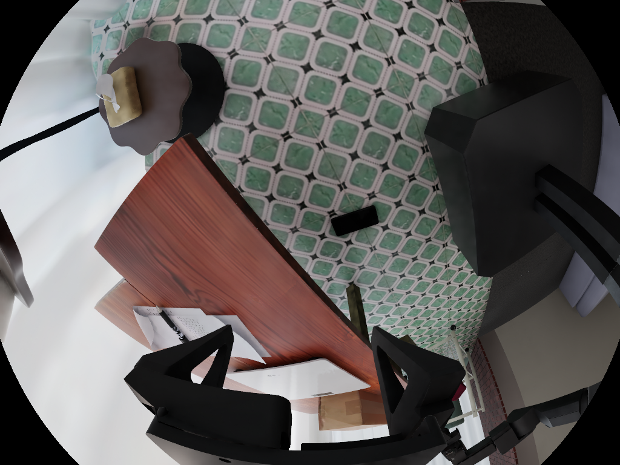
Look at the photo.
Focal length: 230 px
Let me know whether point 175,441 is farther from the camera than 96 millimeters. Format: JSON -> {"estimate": false}
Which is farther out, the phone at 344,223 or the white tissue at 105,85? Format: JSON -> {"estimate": "phone"}
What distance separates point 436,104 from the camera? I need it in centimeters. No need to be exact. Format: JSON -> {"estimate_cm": 54}
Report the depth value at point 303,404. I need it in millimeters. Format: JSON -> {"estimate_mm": 668}
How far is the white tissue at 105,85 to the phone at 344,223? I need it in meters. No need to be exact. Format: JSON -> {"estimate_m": 0.81}
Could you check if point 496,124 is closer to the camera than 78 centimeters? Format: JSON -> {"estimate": true}
